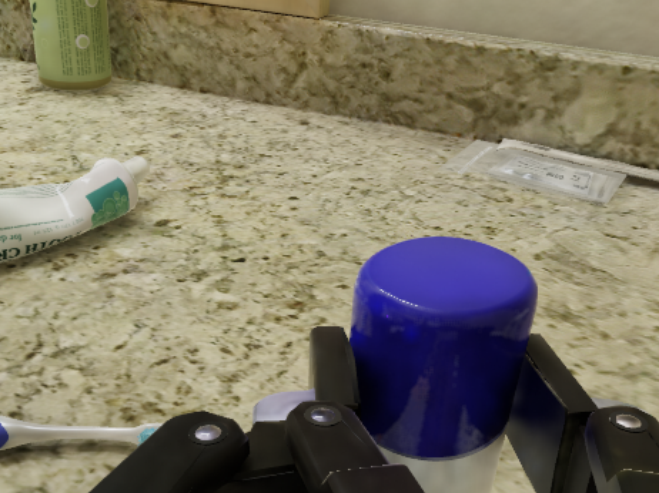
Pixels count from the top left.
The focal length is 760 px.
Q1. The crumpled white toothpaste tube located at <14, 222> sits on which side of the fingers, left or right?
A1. Left

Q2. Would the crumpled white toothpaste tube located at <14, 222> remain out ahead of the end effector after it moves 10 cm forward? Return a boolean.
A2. True

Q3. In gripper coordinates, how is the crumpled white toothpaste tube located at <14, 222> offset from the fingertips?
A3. Left by 17.2 cm, down by 3.0 cm and forward by 23.6 cm

